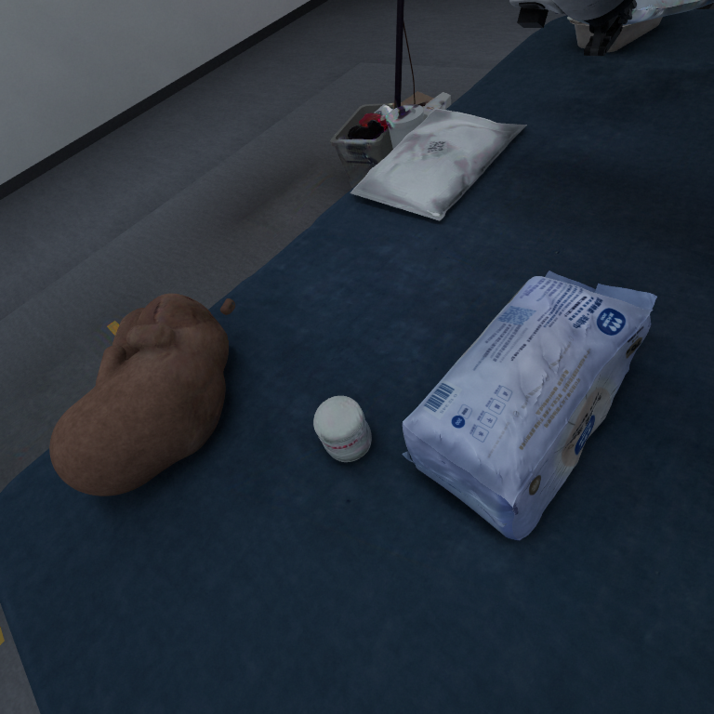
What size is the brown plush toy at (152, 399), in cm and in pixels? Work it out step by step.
Physical size ≈ 23.5 cm
Edges: (92, 495), (209, 310)
Size in the image = √((209 - 92)² + (495 - 310)²) = 219 px
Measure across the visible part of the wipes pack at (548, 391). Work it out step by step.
Physical size ≈ 13.6 cm
Edges: (478, 337), (596, 428)
Size in the image = √((596 - 478)² + (428 - 337)²) = 149 px
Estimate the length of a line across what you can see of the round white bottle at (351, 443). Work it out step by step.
Physical size ≈ 4.8 cm
Edges: (327, 452), (371, 437)
Size in the image = √((371 - 327)² + (452 - 437)²) = 46 px
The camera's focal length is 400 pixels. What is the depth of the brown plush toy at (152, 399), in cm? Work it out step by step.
Depth = focal length · physical size / size in the image = 400 · 23.5 / 219 = 42.9 cm
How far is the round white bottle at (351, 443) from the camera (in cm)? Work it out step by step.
Depth = focal length · physical size / size in the image = 400 · 4.8 / 46 = 41.7 cm
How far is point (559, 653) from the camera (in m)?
0.30
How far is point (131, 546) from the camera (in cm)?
42.5
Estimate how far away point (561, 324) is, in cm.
35.0
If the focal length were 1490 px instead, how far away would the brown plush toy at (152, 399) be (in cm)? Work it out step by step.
Depth = focal length · physical size / size in the image = 1490 · 23.5 / 219 = 159.9 cm
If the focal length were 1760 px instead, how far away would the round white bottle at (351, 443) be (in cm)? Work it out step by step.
Depth = focal length · physical size / size in the image = 1760 · 4.8 / 46 = 183.7 cm
